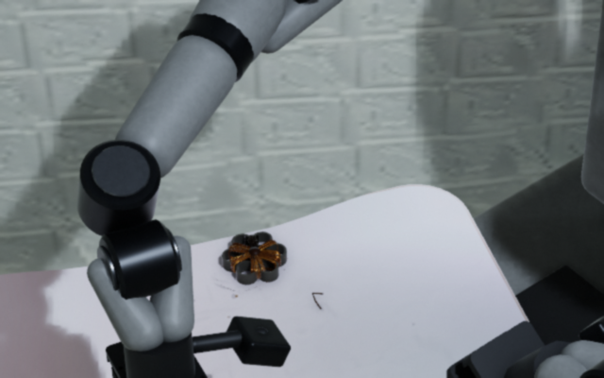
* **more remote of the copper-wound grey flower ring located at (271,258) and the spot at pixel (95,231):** The copper-wound grey flower ring located at (271,258).
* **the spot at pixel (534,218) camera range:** 1.91 m.
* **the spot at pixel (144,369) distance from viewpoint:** 1.40 m.
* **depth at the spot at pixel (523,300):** 1.81 m.
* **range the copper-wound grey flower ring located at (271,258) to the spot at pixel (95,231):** 0.37 m.
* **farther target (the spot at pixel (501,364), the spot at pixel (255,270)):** The spot at pixel (255,270).
